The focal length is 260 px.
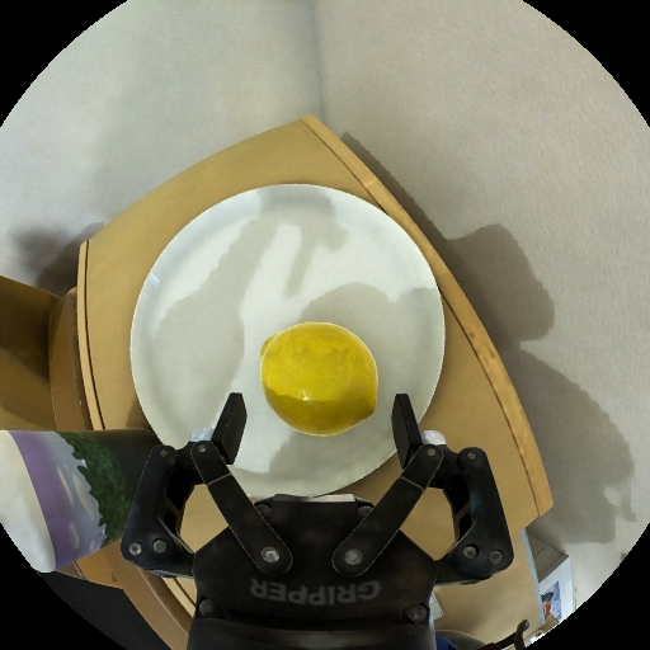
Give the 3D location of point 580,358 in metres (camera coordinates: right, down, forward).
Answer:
(0.260, 0.034, 0.174)

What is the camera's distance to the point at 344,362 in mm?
127

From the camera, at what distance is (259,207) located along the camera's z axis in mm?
232

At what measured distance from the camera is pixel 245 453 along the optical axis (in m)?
0.176

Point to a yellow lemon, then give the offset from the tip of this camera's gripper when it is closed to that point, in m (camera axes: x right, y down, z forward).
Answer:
[318, 399], offset (0.001, -0.005, -0.034)

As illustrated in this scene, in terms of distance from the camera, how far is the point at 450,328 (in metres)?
0.197

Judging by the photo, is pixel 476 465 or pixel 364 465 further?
pixel 364 465

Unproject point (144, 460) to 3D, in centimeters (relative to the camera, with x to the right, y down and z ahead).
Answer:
(-13.6, 10.2, 14.6)

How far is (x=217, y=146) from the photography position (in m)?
0.418

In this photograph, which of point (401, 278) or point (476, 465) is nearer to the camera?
point (476, 465)

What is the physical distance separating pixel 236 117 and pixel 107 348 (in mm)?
462

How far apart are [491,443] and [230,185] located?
0.363m

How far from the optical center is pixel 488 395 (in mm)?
180

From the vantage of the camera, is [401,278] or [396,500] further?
[401,278]

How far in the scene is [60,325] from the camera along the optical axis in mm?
283

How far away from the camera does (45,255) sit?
13.54 inches

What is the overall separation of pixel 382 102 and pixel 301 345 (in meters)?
0.365

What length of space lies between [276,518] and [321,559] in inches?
0.88
